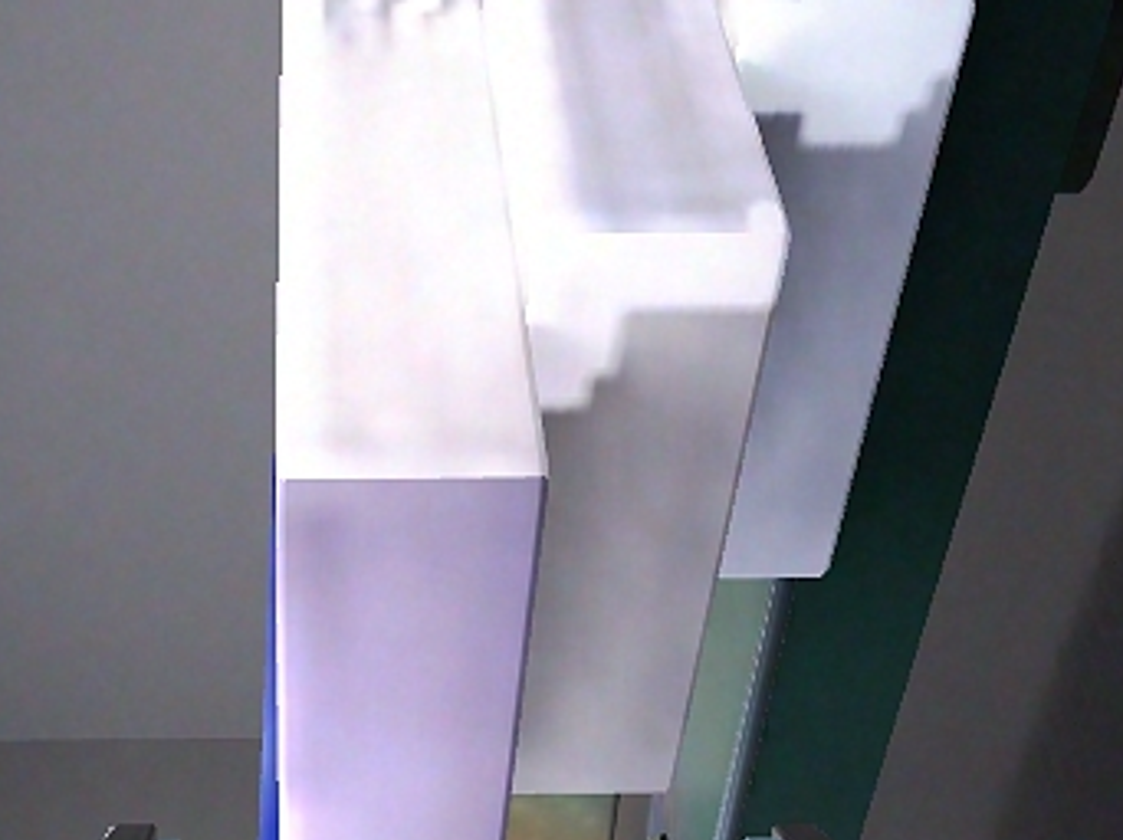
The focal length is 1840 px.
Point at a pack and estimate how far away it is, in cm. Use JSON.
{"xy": [408, 418], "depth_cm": 20.9}
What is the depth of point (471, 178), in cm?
24.4
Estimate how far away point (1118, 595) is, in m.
1.90
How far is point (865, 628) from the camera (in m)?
0.36
